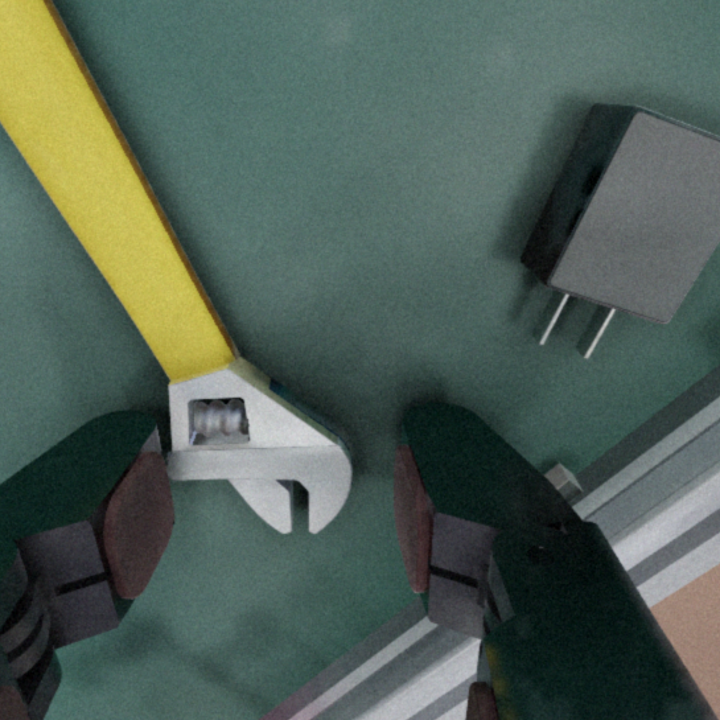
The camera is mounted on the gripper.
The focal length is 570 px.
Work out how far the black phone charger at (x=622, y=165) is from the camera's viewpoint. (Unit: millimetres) Around 123 millimetres.
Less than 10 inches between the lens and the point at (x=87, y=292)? Yes
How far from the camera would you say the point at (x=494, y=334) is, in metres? The depth is 0.162 metres.
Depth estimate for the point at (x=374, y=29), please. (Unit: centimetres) Maybe 12.9 centimetres.
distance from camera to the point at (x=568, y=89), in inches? I'd say 5.4 inches.
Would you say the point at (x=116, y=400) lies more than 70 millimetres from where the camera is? Yes
